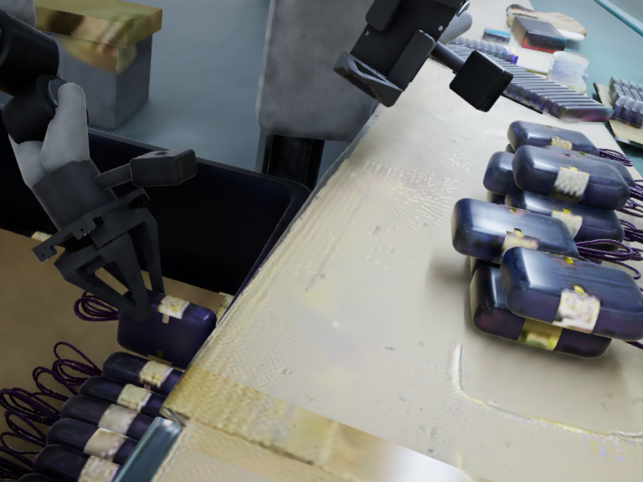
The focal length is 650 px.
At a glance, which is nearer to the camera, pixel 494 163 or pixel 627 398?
pixel 627 398

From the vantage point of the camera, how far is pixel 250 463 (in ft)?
0.993

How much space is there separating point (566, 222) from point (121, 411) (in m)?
0.369

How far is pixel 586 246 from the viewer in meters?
0.514

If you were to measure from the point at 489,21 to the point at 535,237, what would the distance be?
1.448 metres

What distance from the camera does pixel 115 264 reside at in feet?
1.919

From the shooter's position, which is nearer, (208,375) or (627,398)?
(208,375)

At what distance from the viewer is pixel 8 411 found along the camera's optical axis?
1.564 ft

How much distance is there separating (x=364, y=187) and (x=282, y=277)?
0.193 m

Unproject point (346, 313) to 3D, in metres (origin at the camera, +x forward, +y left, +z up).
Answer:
(0.426, -0.016, -0.047)

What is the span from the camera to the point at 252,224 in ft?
2.447

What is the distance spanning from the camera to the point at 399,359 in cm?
39.5

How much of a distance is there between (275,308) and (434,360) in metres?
0.104

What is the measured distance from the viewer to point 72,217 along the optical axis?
1.732 ft

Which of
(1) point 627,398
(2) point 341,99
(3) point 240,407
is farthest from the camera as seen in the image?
(2) point 341,99

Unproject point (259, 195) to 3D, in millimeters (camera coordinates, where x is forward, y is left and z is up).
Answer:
(727, 69, 51)

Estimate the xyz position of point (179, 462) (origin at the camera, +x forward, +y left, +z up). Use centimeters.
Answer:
(29.5, 6.5, -10.2)

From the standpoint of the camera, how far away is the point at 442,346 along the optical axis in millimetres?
414

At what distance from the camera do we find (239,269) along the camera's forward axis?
77.7cm

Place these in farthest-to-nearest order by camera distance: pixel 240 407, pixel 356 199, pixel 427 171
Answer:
pixel 427 171 > pixel 356 199 > pixel 240 407

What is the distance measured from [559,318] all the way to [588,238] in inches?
5.18

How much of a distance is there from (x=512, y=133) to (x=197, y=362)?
0.483 meters

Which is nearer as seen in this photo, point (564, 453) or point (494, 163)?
point (564, 453)
